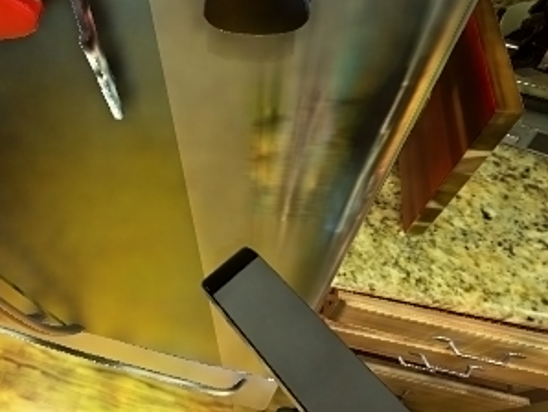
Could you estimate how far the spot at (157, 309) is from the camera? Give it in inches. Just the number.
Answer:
21.8
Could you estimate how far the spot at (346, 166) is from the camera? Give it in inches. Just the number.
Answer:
9.1
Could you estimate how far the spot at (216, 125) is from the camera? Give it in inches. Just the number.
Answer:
8.1
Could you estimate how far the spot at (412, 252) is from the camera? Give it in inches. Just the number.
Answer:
30.5
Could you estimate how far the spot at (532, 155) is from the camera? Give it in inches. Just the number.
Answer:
35.0
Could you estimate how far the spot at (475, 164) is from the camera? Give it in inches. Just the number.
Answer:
22.9
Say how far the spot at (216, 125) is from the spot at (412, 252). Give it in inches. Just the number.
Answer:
24.5
